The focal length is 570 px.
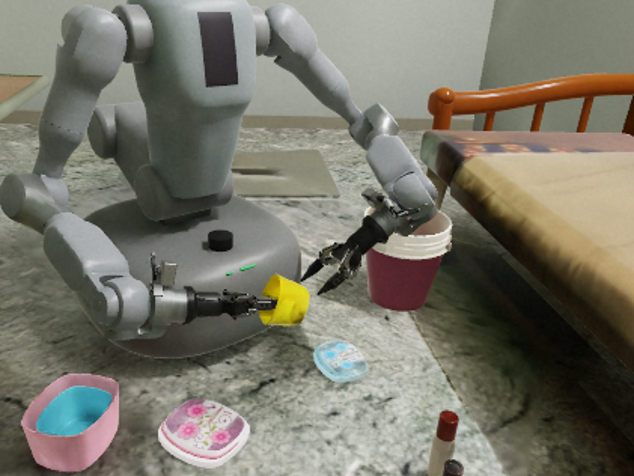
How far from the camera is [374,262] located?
63.84 inches

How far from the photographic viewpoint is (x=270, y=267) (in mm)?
1386

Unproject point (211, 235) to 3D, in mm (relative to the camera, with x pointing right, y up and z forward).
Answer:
(-251, 5, 1367)

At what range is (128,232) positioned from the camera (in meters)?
1.418

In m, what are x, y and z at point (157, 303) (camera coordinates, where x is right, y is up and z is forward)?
(-0.277, -0.114, 0.997)

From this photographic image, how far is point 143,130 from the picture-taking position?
1.494 metres

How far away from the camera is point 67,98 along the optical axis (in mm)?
1108

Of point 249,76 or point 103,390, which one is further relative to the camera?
point 249,76

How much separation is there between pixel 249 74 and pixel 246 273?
1.478 ft

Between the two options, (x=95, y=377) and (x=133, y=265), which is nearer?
(x=95, y=377)

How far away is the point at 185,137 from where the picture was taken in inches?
49.08

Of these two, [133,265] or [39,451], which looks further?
[133,265]

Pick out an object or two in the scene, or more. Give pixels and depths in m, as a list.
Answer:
- yellow container (292, 306): 1.130 m
- pink floral lid (214, 440): 1.144 m
- pink plastic container (91, 448): 1.080 m

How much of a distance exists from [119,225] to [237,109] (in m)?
0.451

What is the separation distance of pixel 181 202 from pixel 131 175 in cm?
24.6

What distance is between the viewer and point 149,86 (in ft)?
3.941

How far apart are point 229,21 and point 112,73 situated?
0.856 feet

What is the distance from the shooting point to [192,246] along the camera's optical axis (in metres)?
1.370
